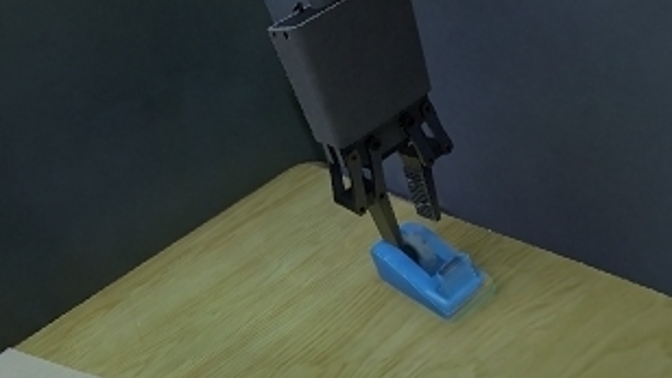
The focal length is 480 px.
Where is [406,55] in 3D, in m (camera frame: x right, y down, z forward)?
(0.050, -0.098, 0.360)

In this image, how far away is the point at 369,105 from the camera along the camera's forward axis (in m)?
0.355

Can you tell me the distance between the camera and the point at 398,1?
1.121 feet

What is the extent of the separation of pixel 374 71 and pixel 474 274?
198 mm

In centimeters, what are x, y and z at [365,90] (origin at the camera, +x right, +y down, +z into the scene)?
(2.0, -7.1, 34.8)

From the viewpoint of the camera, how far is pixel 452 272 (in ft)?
1.363

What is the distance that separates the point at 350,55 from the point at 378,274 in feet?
0.803

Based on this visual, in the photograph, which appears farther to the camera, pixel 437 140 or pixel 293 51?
pixel 437 140

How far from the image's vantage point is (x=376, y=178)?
38.2 cm

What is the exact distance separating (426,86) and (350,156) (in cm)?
8.1

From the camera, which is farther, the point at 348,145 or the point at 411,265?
the point at 411,265

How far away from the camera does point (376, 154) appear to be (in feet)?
1.233

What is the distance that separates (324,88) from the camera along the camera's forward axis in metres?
0.329

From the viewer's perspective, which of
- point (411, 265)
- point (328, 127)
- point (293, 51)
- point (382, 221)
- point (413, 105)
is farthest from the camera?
point (411, 265)

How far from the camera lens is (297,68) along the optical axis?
0.331 meters

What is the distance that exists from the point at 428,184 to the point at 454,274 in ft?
0.254

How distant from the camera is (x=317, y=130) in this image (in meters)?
0.365
